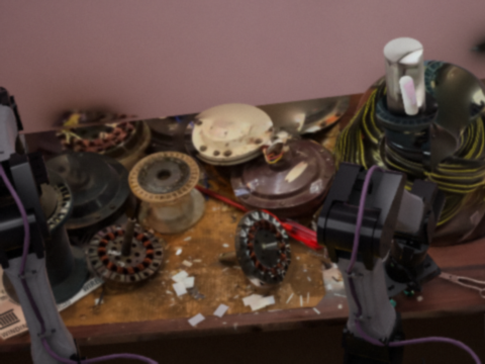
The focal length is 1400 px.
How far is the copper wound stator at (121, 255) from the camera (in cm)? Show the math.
Actual span ~ 13.8 cm
Endpoints: (92, 268), (163, 239)
Apparent span = sqrt((163 - 92)**2 + (268 - 239)**2) = 77 px
Distance = focal length * actual span / apparent span = 1400 * 13.8 / 77 = 250.9 cm
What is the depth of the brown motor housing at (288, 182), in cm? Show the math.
Actual span ~ 13.4 cm
Endpoints: (264, 153), (311, 208)
Apparent span = sqrt((311 - 264)**2 + (208 - 153)**2) = 72 px
Distance = focal length * actual span / apparent span = 1400 * 13.4 / 72 = 260.6 cm
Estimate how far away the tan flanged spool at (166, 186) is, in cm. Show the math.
Actual span ~ 15.5 cm
Endpoints: (157, 152), (180, 234)
Apparent span = sqrt((180 - 157)**2 + (234 - 152)**2) = 85 px
Distance = focal length * actual span / apparent span = 1400 * 15.5 / 85 = 255.3 cm
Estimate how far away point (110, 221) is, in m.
2.493
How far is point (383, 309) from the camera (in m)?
2.026
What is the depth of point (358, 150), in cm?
255.2
